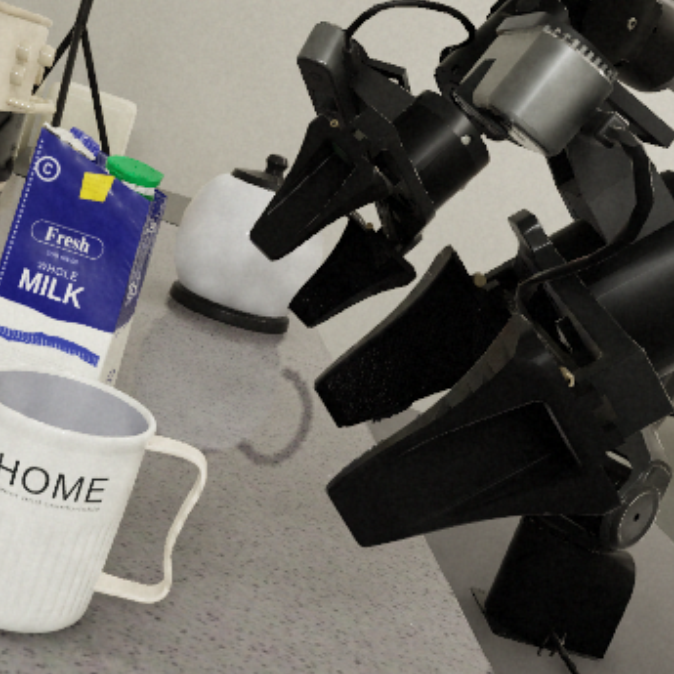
Input: How much depth separates the white cup located at 49,499 from the black stand located at 81,34? Answer in a sentence.
Output: The black stand located at 81,34 is farther from the camera than the white cup located at 49,499 by 45.7 inches.
Input: How much depth separates the point at 297,210 from the point at 495,534? Answer in a sentence.
Output: The point at 495,534 is farther from the camera than the point at 297,210 by 19.1 inches.
Input: How much depth separates the point at 311,659 from the point at 530,585? Answer in a sentence.
Output: The point at 530,585 is farther from the camera than the point at 311,659 by 11.7 inches.
Input: How much depth separates the point at 49,383 from the point at 192,276? Answer in a sentence.
Output: The point at 192,276 is farther from the camera than the point at 49,383 by 27.2 inches.
Input: What distance is the point at 426,657 from the camera at? Answer in a sentence.
Output: The point at 426,657 lies at roughly 22.7 inches from the camera.
